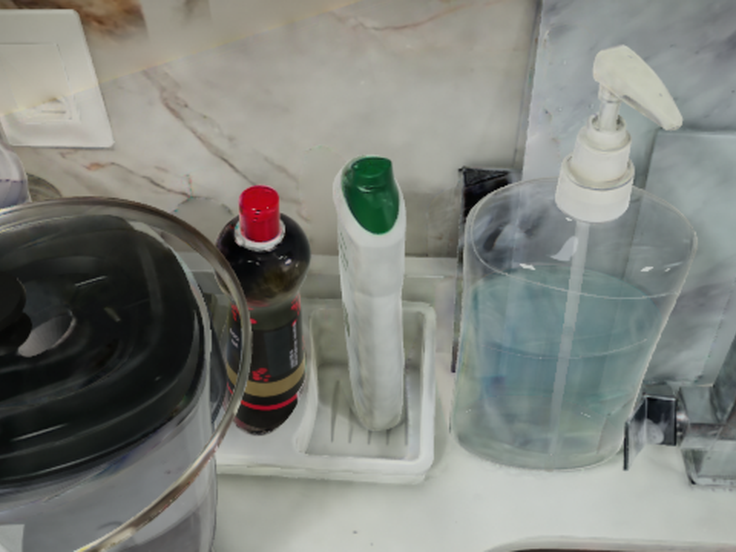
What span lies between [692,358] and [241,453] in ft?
1.270

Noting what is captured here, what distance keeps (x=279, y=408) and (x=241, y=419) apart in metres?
0.041

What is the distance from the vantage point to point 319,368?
0.825 metres

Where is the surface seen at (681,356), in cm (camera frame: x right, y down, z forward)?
(26.4, 6.8, 75.8)

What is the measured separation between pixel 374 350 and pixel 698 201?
0.266 m

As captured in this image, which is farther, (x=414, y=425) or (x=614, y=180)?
(x=414, y=425)

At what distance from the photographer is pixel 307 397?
0.747m

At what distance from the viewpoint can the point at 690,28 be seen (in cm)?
59.4

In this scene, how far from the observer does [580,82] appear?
0.625 m

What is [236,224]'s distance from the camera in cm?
61.6

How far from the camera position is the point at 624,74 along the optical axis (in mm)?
493

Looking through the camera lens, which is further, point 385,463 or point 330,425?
point 330,425

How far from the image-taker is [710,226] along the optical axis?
678mm

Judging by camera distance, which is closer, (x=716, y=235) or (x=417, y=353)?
(x=716, y=235)

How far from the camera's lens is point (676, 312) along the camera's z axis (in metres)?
0.731

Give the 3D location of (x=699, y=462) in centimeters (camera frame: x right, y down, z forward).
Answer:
(27.0, 15.2, 73.3)

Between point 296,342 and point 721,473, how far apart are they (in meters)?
0.361
